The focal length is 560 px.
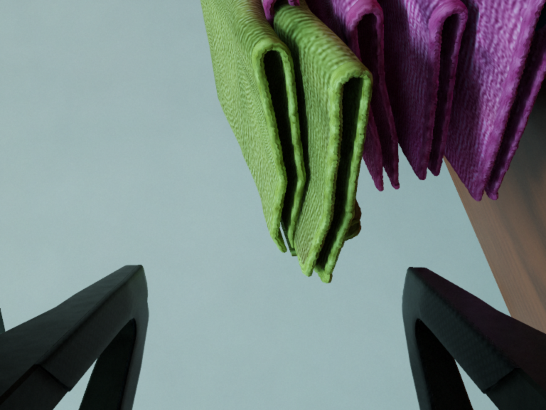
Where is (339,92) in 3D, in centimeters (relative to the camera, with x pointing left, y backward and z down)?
(-1.8, -15.1, -3.0)

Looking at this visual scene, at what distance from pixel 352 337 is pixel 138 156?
0.672 feet

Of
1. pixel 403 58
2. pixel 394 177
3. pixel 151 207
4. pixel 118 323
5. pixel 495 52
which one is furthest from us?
pixel 151 207

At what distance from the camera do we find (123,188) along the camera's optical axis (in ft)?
1.37

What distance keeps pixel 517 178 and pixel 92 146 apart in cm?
30.6

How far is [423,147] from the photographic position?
8.38 inches

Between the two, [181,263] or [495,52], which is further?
[181,263]

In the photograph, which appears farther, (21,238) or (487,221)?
(21,238)

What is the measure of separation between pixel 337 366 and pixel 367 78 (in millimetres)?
262

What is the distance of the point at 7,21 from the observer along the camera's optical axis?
462 millimetres

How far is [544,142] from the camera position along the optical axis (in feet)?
0.71

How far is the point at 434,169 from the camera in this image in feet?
0.75

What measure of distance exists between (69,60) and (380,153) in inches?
12.28

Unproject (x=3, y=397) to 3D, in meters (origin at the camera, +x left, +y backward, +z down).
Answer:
(0.037, -0.077, 0.027)

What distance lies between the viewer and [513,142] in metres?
0.19

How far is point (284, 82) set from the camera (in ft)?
0.57

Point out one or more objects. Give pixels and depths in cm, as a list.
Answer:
- green folded cloth (296, 126): 18.1 cm

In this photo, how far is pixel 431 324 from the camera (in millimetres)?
125
